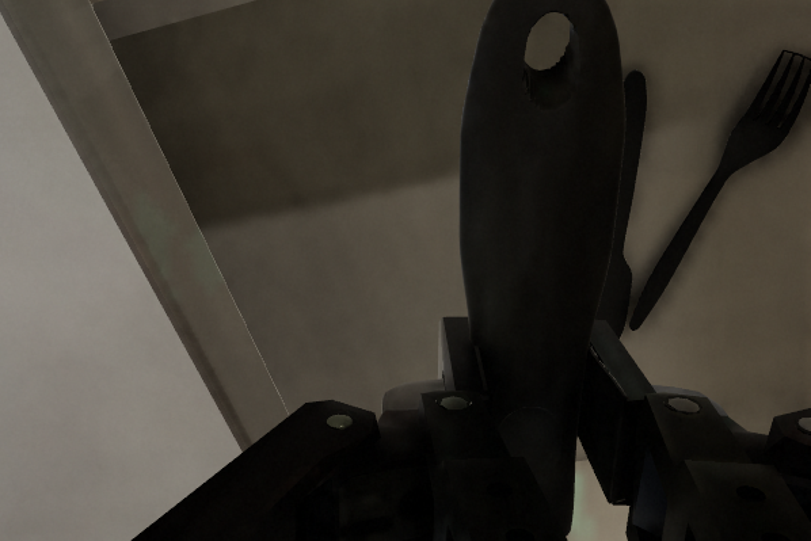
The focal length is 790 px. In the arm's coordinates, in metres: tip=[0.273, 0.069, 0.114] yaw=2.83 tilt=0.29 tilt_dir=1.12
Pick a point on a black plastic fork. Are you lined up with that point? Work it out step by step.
Black plastic fork: pixel (746, 133)
Spot straight below the gripper: (471, 45)
Offset right in the image: about 0.119 m
Offset up in the image: about -0.031 m
Image right, in the arm's axes = (cos(yaw), sin(yaw)) = (cos(2.83), sin(2.83)) = (-0.952, 0.307)
Image up, in the arm's axes = (-sin(yaw), cos(yaw)) = (-0.307, -0.952)
Move = offset right * image right + offset up * image up = 0.119 * (-0.952, 0.307) + (-0.031) * (-0.307, -0.952) = (-0.104, 0.066) m
Target = tip + move = (0.273, 0.069) + (-0.104, 0.066) = (0.169, 0.135) m
Length of the move = sqrt((-0.104)^2 + 0.066^2) = 0.123 m
Lined up (within 0.02 m)? 0.123 >= 0.02, so no
